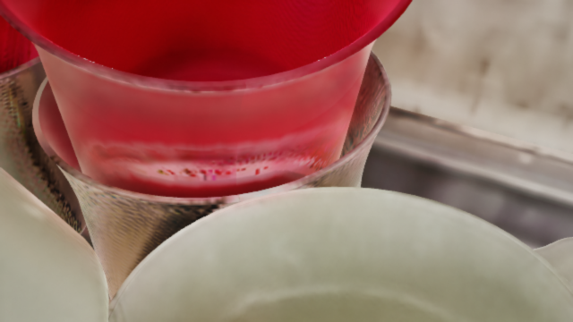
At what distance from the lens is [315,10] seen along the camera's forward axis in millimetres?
221

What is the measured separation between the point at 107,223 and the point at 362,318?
0.064 metres

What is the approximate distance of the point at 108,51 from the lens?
0.756ft

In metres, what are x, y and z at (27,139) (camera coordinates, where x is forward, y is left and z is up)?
(0.245, 0.075, 0.006)

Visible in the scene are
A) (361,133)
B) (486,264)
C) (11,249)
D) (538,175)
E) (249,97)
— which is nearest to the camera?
(11,249)

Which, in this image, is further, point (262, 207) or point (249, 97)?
point (262, 207)

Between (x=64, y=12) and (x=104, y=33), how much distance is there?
0.074 ft

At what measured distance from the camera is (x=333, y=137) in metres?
0.193

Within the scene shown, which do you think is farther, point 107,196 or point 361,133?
point 361,133

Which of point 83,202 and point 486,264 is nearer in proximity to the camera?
point 486,264

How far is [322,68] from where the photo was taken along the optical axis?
14.7cm

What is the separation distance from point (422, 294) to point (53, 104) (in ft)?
0.343

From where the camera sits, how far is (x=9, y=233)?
11.4cm

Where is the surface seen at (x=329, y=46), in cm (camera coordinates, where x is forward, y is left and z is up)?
(22.2, -1.1, 3.0)

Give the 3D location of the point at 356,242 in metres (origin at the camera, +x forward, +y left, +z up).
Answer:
(0.185, -0.015, -0.018)

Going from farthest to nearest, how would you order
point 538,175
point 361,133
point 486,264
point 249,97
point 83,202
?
point 538,175
point 361,133
point 83,202
point 486,264
point 249,97

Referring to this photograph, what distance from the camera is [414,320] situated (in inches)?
7.48

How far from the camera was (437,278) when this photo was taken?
7.16 inches

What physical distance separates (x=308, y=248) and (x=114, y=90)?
5.8 centimetres

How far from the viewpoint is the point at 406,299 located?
0.188 m

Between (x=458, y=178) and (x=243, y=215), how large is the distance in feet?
0.355

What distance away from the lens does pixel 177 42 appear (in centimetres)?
24.6
